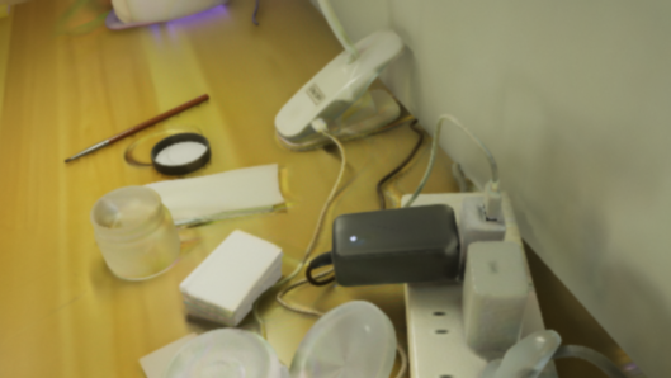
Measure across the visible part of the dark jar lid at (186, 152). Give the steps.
True size ≈ 5.3 cm
Opposite edges: (152, 161), (210, 146)
Size in the image = √((210 - 152)² + (161 - 146)²) = 60 px
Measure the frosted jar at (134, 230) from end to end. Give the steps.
True size ≈ 6.6 cm
Opposite edges: (115, 190), (155, 273)
Size in the image = √((155 - 115)² + (273 - 190)²) = 92 px
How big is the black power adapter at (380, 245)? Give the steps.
True size ≈ 7.0 cm
Opposite edges: (331, 249), (460, 241)
Size in the image = √((460 - 331)² + (249 - 241)²) = 129 px
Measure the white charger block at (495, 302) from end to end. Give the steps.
True size ≈ 5.5 cm
Opposite edges: (495, 241), (495, 349)
Size in the image = 349 - 241 = 108 px
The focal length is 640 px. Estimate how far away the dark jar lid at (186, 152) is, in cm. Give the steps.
Distance from the camera = focal length · true size / size in the image = 640 · 5.3 / 60 = 56.5 cm
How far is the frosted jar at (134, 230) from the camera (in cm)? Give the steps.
Distance from the camera = focal length · true size / size in the image = 640 · 6.6 / 92 = 45.9 cm
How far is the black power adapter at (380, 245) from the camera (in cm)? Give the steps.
Distance from the camera = focal length · true size / size in the image = 640 · 7.0 / 129 = 34.7 cm
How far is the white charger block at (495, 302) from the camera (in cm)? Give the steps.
Distance from the camera = focal length · true size / size in the image = 640 · 5.5 / 108 = 32.6 cm
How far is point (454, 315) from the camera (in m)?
0.347
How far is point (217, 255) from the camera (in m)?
0.420
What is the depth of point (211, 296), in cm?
39.1
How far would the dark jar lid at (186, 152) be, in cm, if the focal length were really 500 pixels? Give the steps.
Distance from the camera = focal length · true size / size in the image = 500 · 5.3 / 60 = 44.2 cm
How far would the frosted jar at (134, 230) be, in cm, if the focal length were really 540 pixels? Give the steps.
Distance from the camera = focal length · true size / size in the image = 540 · 6.6 / 92 = 38.7 cm
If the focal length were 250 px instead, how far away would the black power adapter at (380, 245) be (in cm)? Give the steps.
Distance from the camera = focal length · true size / size in the image = 250 · 7.0 / 129 = 13.6 cm
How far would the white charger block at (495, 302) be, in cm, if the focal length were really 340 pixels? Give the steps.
Distance from the camera = focal length · true size / size in the image = 340 · 5.5 / 108 = 17.3 cm
